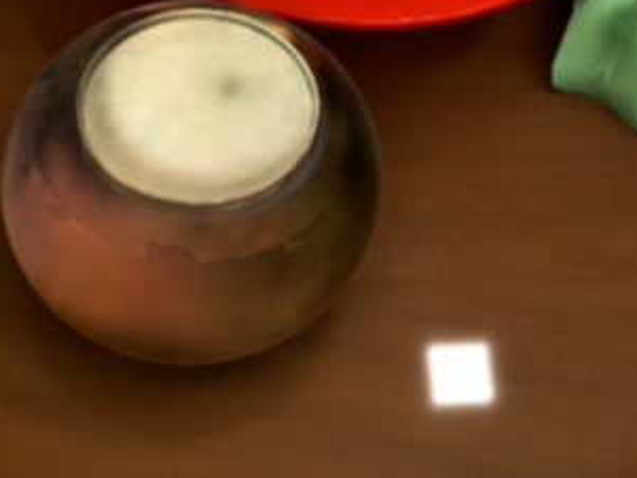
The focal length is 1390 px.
Input: ok so the spot at (536, 159) and the spot at (216, 113), which one is further away from the camera in this shot
A) the spot at (536, 159)
B) the spot at (216, 113)
Output: A
Input: What's the distance to the spot at (235, 415) from the camera position?
A) 0.509 metres
B) 0.158 metres
C) 0.284 metres
Output: C
Input: Need depth of the spot at (206, 428) from the camera.
A) 0.282 metres
B) 0.546 metres
C) 1.055 metres
Output: A
Input: Which is further off, the spot at (53, 127) or the spot at (451, 288)?
A) the spot at (53, 127)
B) the spot at (451, 288)
Output: B
